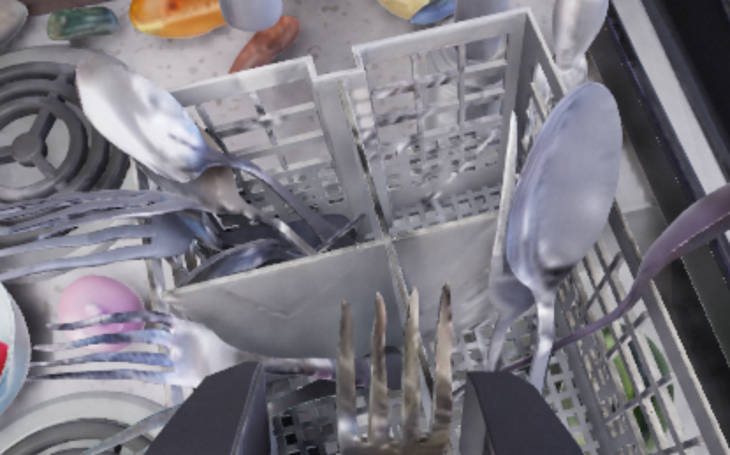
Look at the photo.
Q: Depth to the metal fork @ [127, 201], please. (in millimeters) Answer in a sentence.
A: From the viewpoint of this photo, the metal fork @ [127, 201] is 188 mm away.
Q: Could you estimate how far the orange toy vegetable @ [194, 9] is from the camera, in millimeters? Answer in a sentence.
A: The camera sees the orange toy vegetable @ [194, 9] at a depth of 365 mm.
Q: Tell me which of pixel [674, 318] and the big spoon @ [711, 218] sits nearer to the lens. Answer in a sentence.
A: The nearer to the camera, of pixel [674, 318] and the big spoon @ [711, 218], is the big spoon @ [711, 218].
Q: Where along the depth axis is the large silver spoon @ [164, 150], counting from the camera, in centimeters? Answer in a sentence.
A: Measured from the camera, the large silver spoon @ [164, 150] is 23.1 cm away.
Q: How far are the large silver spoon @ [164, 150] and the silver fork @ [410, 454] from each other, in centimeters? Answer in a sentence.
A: A straight line from the large silver spoon @ [164, 150] to the silver fork @ [410, 454] would be 12.2 cm long.
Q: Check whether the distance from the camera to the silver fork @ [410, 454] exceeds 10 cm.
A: yes
